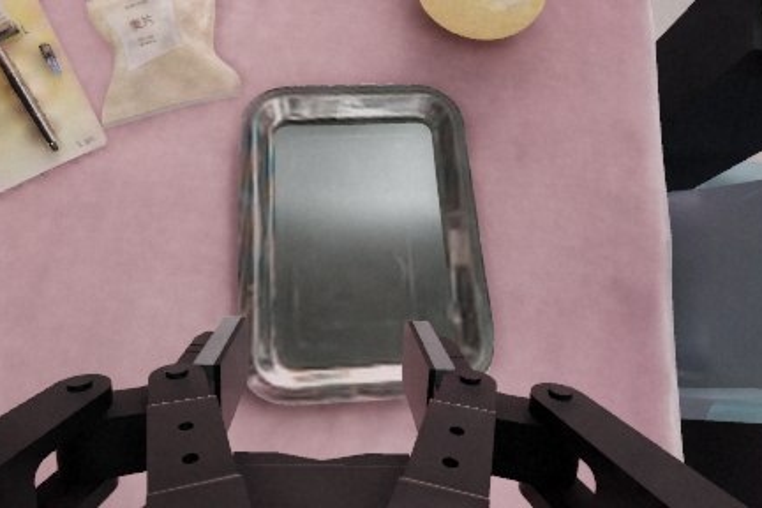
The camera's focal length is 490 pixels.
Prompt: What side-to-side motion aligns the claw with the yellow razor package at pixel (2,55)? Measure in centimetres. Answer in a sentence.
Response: The lateral offset of the yellow razor package from the gripper fingertips is 27 centimeters left.

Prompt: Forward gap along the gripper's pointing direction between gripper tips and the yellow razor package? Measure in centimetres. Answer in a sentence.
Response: In the gripper's forward direction, the gap from the tips to the yellow razor package measures 30 centimeters.

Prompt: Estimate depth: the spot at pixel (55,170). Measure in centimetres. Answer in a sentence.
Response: Measured from the camera, the spot at pixel (55,170) is 40 centimeters away.

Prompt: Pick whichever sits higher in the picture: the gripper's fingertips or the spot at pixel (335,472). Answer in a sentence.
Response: In the picture, the gripper's fingertips appear higher than the spot at pixel (335,472).

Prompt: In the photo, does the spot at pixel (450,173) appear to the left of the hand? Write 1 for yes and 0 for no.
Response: 0

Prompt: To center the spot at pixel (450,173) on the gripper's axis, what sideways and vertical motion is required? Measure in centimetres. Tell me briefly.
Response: Go 10 centimeters right and 4 centimeters up.

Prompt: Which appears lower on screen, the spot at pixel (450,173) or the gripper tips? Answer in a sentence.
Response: In the image, the gripper tips appear lower than the spot at pixel (450,173).

